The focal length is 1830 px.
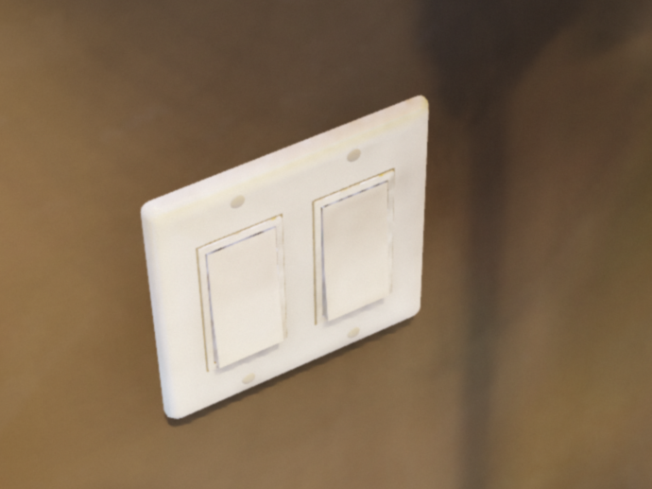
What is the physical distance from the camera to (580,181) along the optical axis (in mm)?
730

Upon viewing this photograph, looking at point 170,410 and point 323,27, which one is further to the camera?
point 170,410

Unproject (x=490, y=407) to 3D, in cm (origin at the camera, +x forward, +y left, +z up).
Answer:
(80.8, -7.3, -7.2)

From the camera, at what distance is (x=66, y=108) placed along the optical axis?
562 millimetres

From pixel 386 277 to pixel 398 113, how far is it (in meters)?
0.076

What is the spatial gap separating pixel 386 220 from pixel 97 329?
0.370 feet

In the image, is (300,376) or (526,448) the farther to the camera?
(526,448)

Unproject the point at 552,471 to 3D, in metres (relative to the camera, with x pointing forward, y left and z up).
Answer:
(0.876, -0.108, -0.109)

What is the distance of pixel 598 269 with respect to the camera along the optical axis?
779 mm

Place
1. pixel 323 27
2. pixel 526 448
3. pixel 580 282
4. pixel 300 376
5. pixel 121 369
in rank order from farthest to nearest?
pixel 526 448, pixel 580 282, pixel 300 376, pixel 121 369, pixel 323 27

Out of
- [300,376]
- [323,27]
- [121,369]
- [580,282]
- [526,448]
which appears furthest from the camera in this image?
[526,448]

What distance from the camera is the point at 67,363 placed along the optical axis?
2.104ft

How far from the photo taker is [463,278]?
73.2 cm

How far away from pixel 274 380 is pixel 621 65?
0.590ft

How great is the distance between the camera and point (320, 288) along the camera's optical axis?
2.219 ft

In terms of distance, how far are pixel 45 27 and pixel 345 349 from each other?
0.757 feet

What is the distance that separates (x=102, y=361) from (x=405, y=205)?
0.408ft

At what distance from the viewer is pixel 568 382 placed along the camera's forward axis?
2.718 ft

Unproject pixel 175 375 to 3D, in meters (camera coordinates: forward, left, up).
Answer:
(0.667, 0.055, -0.048)

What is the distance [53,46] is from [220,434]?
0.222m

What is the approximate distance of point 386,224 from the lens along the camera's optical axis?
67.0 cm

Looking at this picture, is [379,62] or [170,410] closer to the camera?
[379,62]

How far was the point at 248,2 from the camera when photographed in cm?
57.3
